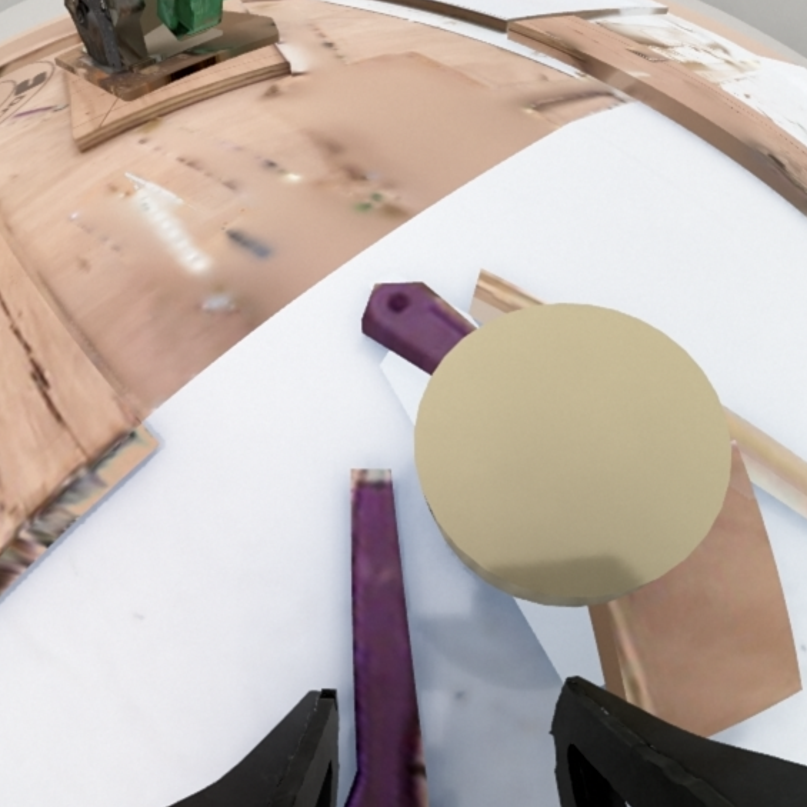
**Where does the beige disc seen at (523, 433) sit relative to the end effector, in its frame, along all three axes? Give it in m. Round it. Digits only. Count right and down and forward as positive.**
0.03, -0.04, 0.07

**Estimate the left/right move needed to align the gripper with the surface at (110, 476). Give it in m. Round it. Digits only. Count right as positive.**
-0.12

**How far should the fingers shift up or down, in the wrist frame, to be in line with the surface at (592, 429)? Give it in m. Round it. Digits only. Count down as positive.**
-0.04

